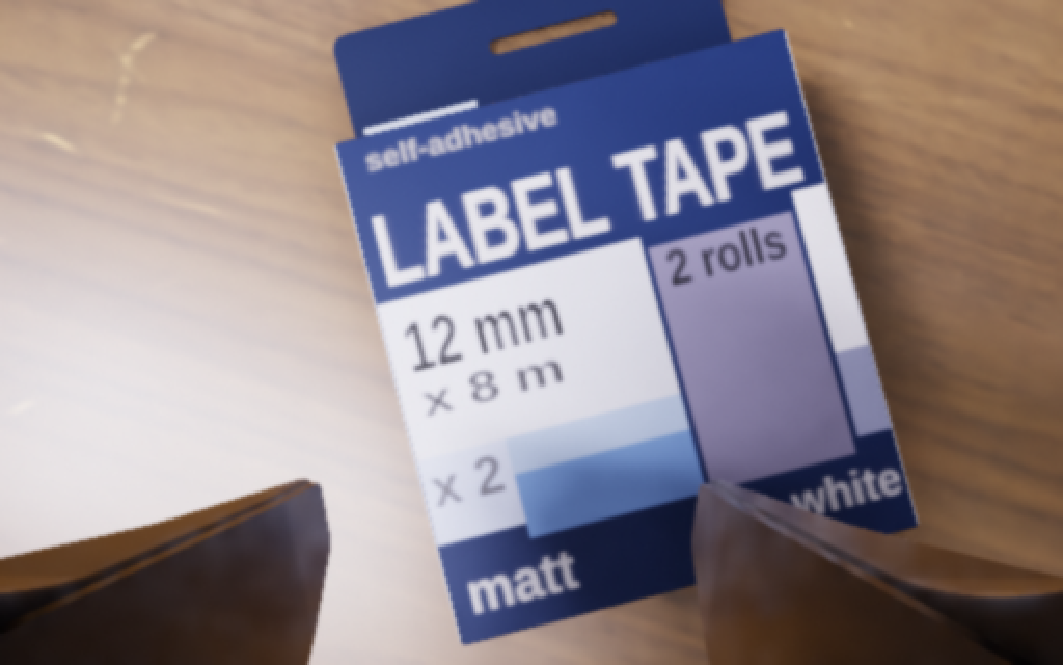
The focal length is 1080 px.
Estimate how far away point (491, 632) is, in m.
0.175
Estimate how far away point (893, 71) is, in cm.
21.6
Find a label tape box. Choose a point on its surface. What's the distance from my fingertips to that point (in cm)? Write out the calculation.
Where the fingertips would meet: pixel (510, 508), depth ≈ 13.1 cm
Label tape box: pixel (559, 204), depth ≈ 17.8 cm
Forward = object depth - fingertip depth = 17.8 - 13.1 = 4.7 cm
Right of the fingertips ≈ 0.7 cm
Down from the fingertips ≈ -4.3 cm
Straight-line distance = sqrt(forward^2 + right^2 + down^2) = sqrt(4.7^2 + 0.7^2 + (-4.3)^2) = 6.4 cm
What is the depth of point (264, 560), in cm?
10.3
